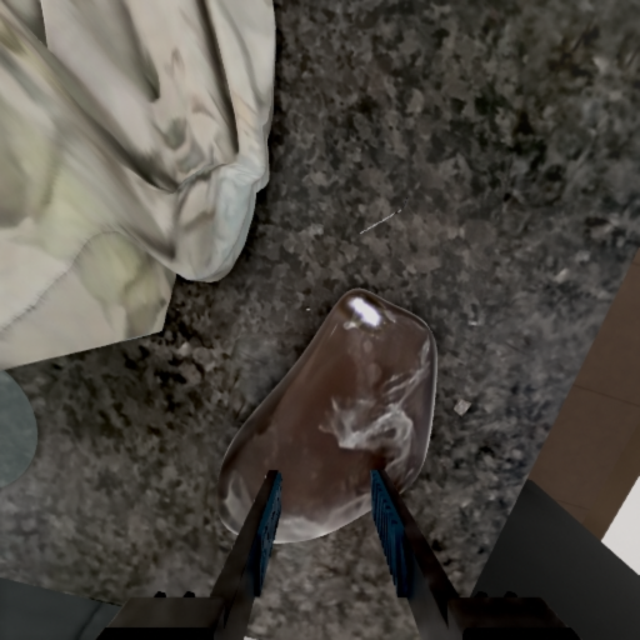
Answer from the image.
Question: Could you estimate how far the spot at pixel (480, 325) is from the camera?
Answer: 17.4 cm

Question: Estimate depth: the spot at pixel (301, 80).
Answer: 15.1 cm

Question: how far between the spot at pixel (480, 325) and the spot at pixel (70, 56)
Answer: 30.9 cm

Question: Can you tell how far the spot at pixel (405, 243) is from the camera?
Answer: 16.6 cm

Question: I want to know how far the spot at pixel (33, 379) is from the camera.
Answer: 18.2 cm

Question: Give me the range from the camera to the spot at pixel (520, 300).
Answer: 17.2 cm

Question: How far is the spot at pixel (365, 446) from where the picture was taken?
Answer: 14.9 cm

Question: What's the depth of the spot at pixel (70, 56) in this frame?
Answer: 10.6 cm

